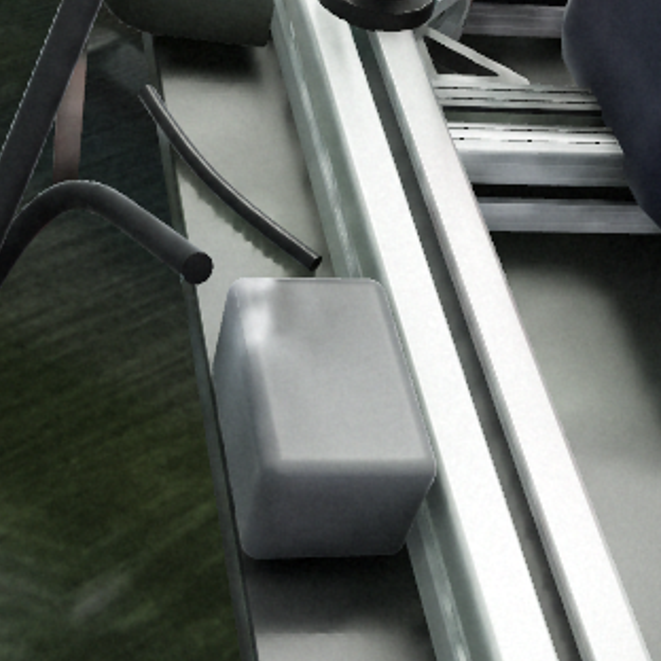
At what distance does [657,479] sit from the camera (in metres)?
0.381

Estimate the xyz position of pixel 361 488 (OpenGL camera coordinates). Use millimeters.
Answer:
(8, -39, -311)

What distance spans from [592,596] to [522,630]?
0.071 ft

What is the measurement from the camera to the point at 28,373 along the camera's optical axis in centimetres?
137.2

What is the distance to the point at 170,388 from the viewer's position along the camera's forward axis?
1.402 meters

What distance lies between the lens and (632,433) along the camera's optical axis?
392mm

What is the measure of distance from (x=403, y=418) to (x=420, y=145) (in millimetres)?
119

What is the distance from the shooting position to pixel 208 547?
1.265 meters

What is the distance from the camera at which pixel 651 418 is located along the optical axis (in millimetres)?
398

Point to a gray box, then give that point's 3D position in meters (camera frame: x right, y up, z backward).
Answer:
(361, 418), at (0.008, -0.022, -0.319)

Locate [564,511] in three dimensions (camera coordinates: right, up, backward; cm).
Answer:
(5.7, -4.5, -31.7)

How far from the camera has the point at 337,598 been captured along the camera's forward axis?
32.8 centimetres

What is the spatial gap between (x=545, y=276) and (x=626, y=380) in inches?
1.88

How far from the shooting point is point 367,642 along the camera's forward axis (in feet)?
1.050

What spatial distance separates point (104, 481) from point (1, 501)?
0.110 m
